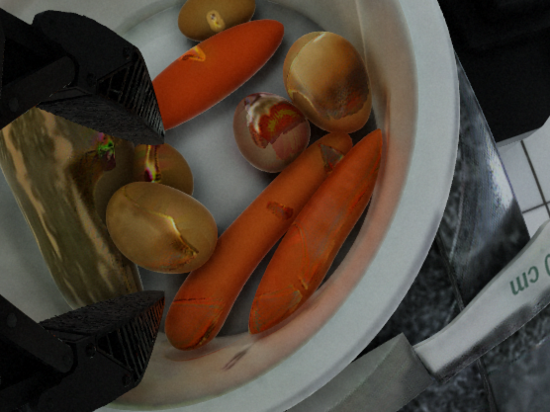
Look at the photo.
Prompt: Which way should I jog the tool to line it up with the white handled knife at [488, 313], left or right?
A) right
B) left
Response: A

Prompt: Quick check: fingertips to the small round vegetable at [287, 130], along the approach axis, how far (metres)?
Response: 0.009 m

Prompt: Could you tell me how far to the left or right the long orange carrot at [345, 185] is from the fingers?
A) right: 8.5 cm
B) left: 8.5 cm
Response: A

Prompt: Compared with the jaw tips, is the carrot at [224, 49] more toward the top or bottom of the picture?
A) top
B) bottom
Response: A

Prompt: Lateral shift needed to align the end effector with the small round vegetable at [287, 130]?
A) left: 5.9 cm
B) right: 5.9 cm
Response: B

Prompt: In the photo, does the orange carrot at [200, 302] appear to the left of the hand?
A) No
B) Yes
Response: A

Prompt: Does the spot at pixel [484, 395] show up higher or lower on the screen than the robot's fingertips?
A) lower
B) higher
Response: A

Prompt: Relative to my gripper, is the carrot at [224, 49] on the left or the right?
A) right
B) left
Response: A

